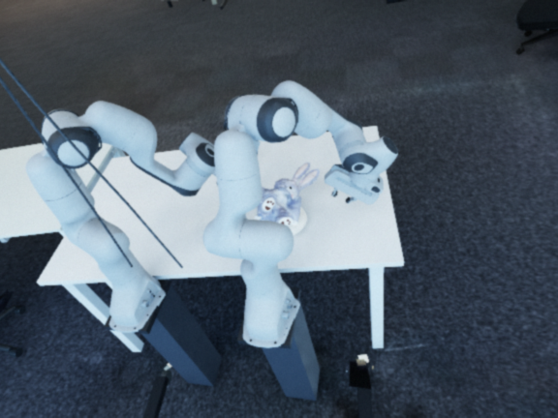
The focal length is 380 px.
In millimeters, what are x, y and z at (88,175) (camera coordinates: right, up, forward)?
(-1011, 178, 1996)

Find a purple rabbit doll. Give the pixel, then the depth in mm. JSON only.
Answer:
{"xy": [279, 209], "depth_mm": 1332}

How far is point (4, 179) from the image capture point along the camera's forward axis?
2.14 metres

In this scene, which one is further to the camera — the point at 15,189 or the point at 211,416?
the point at 15,189

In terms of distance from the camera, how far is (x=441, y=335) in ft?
5.87

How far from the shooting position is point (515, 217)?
2181 mm

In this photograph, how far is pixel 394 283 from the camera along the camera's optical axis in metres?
2.03

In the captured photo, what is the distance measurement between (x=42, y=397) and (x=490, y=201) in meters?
2.74

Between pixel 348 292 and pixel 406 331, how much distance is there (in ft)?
1.15

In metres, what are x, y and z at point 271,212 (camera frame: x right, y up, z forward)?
(-0.025, -0.012, 1.338)

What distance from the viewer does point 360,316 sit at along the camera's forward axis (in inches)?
76.07

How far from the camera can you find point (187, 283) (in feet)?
7.54

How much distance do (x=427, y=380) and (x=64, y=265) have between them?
162.2cm

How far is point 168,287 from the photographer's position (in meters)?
1.40

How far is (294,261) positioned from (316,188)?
380mm

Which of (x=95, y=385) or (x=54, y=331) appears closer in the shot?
(x=95, y=385)

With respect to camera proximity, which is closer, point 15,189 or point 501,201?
point 15,189

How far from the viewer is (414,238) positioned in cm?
221.3
